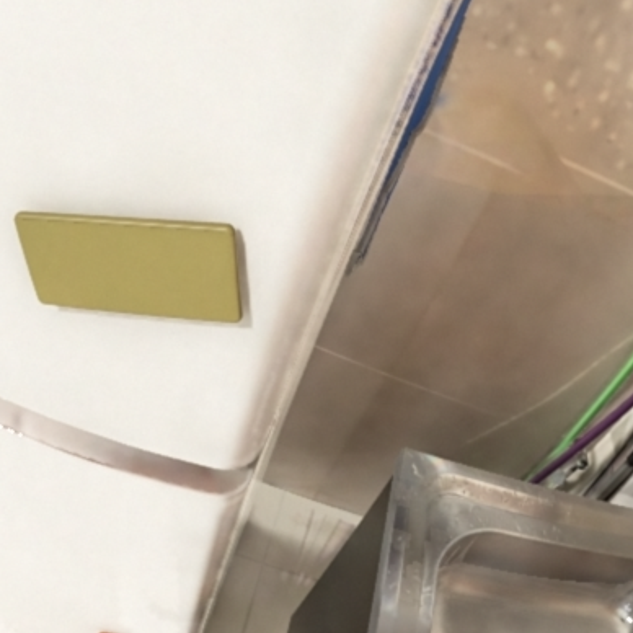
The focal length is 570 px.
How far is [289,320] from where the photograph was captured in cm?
15.0

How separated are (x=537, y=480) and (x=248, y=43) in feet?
3.926

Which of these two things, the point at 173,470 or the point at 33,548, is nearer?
the point at 173,470

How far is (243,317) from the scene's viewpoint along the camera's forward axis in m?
0.146

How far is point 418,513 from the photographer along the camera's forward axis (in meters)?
0.636

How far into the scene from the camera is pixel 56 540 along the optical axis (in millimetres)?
260

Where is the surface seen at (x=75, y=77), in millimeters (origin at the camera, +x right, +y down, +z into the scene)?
(-53, -48, 108)

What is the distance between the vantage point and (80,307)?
14.4cm

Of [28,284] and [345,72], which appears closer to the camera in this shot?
[345,72]

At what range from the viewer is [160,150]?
0.385 ft

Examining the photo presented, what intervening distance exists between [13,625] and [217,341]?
47.4cm

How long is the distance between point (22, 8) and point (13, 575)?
0.347 meters

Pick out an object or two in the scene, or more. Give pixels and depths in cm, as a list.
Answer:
- olive fridge magnet (180, 263): 13.1 cm
- steel sink bowl (597, 565): 66.0 cm

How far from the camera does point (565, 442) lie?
3.683 ft

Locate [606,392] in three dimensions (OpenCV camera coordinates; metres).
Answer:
(0.559, 0.163, 1.022)

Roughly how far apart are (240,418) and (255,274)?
0.186 ft

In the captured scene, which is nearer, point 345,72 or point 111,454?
point 345,72

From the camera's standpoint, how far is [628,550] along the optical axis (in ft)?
2.134
